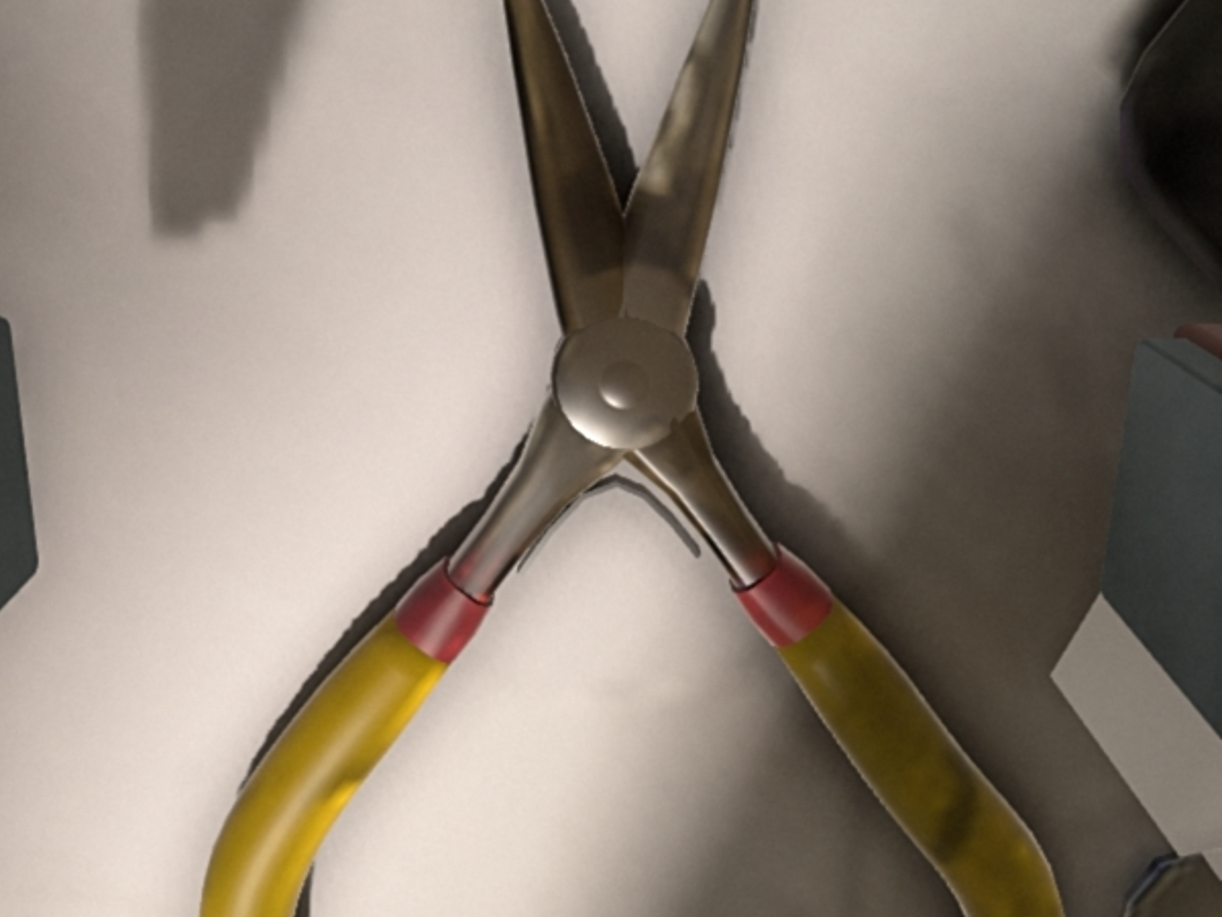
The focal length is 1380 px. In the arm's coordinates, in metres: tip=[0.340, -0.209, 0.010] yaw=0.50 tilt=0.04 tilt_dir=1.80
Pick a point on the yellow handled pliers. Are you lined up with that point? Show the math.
Yellow handled pliers: at (634, 282)
Where the gripper would land: (572, 369)
Offset right in the picture ≈ 0.005 m
Offset up in the picture ≈ 0.007 m
Picture right, in the arm's axes = (cos(yaw), sin(yaw)) = (cos(0.50), sin(0.50)) = (0.878, 0.479)
Picture up, in the arm's axes = (-sin(yaw), cos(yaw)) = (-0.479, 0.878)
Move = offset right × picture right + offset up × picture up = 0.005 × (0.878, 0.479) + 0.007 × (-0.479, 0.878) = (0.001, 0.009) m
Goal = tip + move = (0.340, -0.209) + (0.001, 0.009) = (0.341, -0.200) m
Distance to move = √(0.001² + 0.009²) = 0.009 m
Lined up (within 0.02 m)? 0.009 < 0.02, so yes
